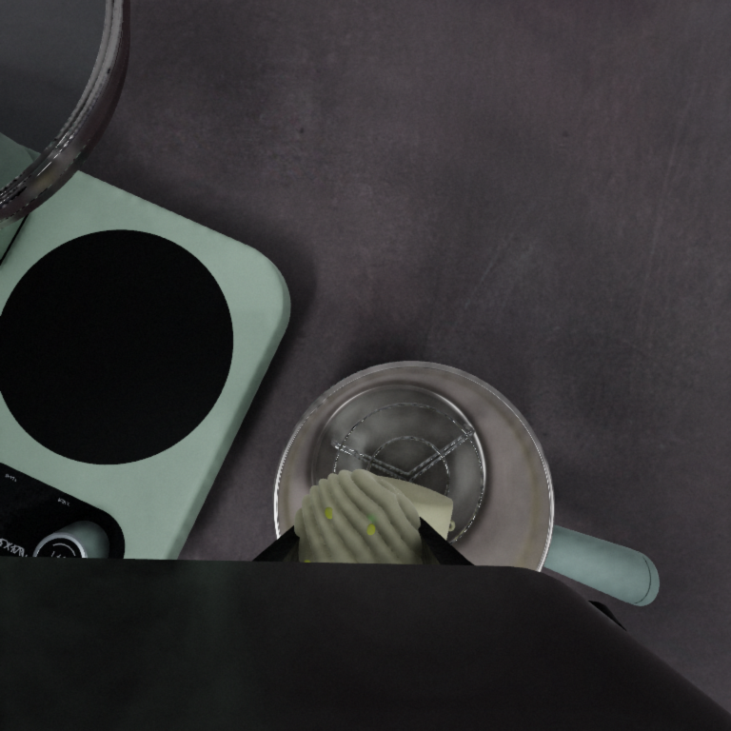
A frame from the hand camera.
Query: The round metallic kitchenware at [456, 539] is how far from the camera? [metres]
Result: Close to 0.244 metres.
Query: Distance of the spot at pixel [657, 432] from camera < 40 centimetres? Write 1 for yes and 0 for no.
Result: 1
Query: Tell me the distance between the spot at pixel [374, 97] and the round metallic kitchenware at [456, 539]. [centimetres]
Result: 36.2 centimetres
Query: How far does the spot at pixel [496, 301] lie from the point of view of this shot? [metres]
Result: 0.295 metres from the camera.
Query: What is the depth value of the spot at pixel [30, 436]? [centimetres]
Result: 22.6 centimetres from the camera.
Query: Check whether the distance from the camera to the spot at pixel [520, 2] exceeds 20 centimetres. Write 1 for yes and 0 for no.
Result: 1
